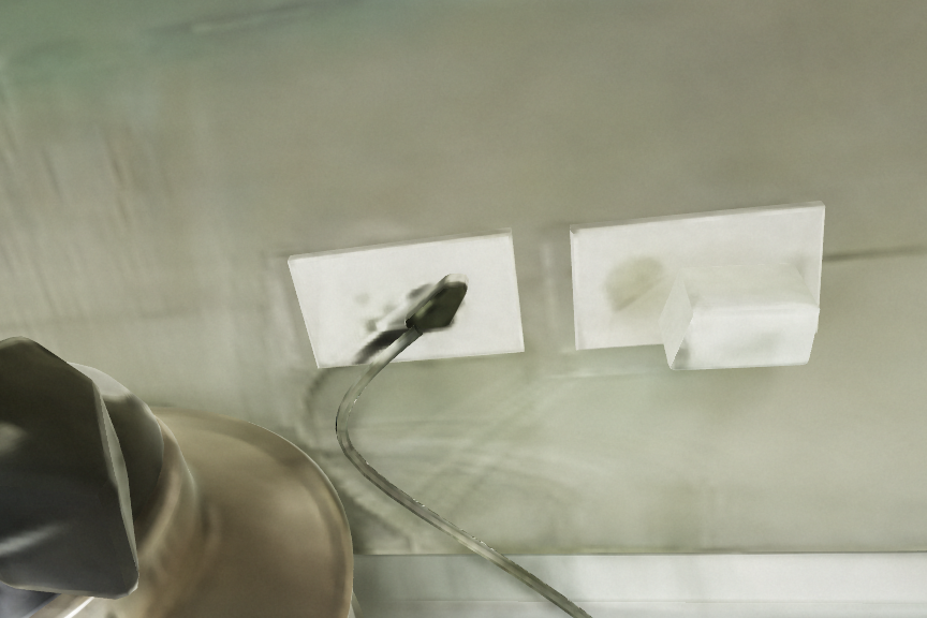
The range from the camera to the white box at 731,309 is 41.7 centimeters.
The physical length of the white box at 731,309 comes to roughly 8.0 centimeters.
